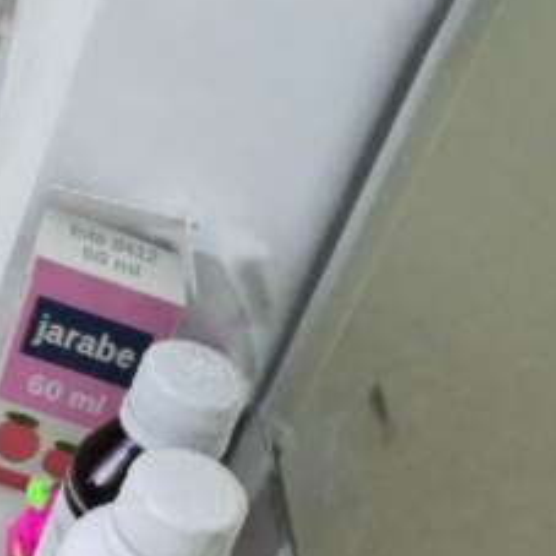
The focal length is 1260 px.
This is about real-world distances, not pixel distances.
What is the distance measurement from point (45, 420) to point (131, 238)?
0.231 feet

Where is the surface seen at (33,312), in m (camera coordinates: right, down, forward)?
(-0.082, 0.011, 0.420)

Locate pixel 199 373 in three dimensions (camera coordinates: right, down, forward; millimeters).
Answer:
(-22, 27, 357)

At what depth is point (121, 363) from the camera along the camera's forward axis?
0.430 metres

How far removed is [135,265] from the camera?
1.401ft

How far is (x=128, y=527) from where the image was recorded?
1.016 feet

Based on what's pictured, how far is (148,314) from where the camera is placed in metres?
0.419

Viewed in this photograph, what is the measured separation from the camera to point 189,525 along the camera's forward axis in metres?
0.304

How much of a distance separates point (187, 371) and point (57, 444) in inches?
4.38

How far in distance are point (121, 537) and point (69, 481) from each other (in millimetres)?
60

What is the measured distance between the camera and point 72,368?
432 millimetres

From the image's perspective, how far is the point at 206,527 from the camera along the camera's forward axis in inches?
12.02

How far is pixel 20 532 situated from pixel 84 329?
0.233ft

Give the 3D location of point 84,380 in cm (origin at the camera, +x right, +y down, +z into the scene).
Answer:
(-6.7, 3.5, 43.4)

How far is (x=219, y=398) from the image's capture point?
351 mm

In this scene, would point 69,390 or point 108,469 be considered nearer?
point 108,469

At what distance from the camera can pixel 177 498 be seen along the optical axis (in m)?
0.310

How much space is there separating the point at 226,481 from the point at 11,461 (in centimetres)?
15.4

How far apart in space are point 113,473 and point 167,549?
2.20 inches
